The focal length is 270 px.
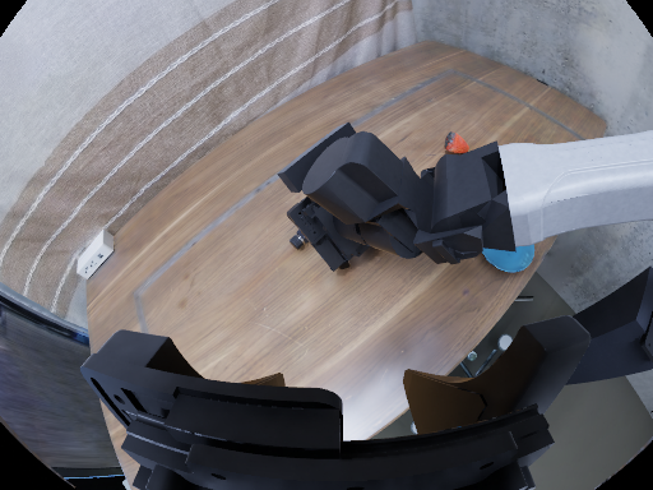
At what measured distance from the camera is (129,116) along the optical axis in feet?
1.453

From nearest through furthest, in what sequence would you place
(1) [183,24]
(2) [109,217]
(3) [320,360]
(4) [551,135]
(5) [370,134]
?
(5) [370,134], (3) [320,360], (1) [183,24], (4) [551,135], (2) [109,217]

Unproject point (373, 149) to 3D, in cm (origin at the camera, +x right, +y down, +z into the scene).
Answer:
(3.3, -6.7, 17.8)

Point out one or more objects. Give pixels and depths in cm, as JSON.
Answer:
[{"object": "white power outlet box", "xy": [95, 250], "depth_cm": 52.6}]

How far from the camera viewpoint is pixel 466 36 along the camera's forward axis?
0.660 metres

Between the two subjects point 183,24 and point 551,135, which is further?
point 551,135

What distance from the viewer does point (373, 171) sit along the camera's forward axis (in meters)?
0.172

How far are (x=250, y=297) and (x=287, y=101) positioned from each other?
584 millimetres

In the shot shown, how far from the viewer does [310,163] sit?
250 millimetres

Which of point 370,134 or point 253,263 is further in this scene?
point 253,263

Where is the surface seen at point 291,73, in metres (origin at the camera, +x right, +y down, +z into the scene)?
(-0.100, -0.489, 0.647)

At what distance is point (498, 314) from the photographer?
30.5 cm

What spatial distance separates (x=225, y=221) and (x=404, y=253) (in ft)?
1.287

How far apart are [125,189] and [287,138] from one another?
449 mm

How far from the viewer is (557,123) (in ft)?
1.460

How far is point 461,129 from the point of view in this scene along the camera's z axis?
491 mm

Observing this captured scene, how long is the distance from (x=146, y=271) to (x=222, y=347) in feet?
0.947

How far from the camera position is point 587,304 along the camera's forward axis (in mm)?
811
